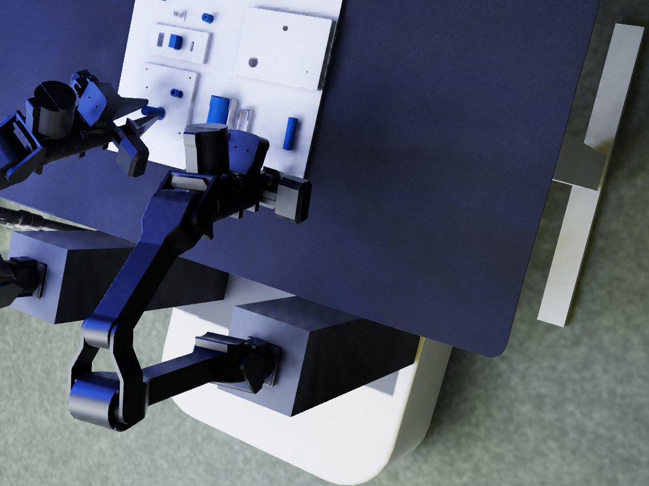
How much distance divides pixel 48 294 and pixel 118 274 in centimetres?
57.4

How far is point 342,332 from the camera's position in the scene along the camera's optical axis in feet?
4.561

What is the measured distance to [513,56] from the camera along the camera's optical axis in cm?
112.9

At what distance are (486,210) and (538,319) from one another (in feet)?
2.858

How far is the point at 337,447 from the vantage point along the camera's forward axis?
188.4cm

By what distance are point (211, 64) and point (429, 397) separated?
100.9cm

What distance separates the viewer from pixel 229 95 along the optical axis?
1318mm

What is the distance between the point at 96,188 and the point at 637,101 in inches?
47.18

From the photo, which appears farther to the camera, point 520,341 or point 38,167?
point 520,341

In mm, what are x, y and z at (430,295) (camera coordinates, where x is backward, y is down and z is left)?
(-1186, 75, -151)

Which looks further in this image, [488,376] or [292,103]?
[488,376]

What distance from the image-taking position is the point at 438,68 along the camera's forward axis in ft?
3.853

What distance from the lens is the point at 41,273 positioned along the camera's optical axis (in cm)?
149.6

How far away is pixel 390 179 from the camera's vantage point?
120.9 centimetres

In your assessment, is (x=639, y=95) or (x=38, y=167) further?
(x=639, y=95)

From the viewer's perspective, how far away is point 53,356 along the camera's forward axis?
2.638 meters

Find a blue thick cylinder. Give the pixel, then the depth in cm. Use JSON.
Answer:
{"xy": [217, 115], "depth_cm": 129.1}

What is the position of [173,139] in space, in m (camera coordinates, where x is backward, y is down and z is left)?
(-1.366, -0.171, 0.249)
